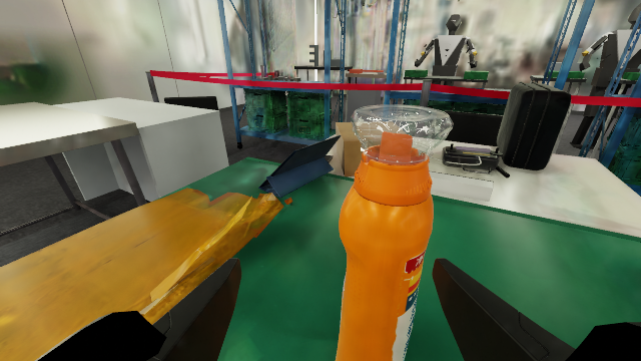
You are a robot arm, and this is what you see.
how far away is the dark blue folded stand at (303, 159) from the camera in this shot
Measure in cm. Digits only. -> 75.5
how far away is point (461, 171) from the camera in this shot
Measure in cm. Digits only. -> 87.6
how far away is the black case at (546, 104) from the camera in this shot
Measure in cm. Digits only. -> 78.3
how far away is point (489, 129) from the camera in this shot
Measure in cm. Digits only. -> 154.0
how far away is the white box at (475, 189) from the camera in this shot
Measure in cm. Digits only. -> 70.0
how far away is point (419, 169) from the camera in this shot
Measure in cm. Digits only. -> 17.7
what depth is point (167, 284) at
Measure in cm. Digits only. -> 41.2
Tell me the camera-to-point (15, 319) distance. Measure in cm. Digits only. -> 37.5
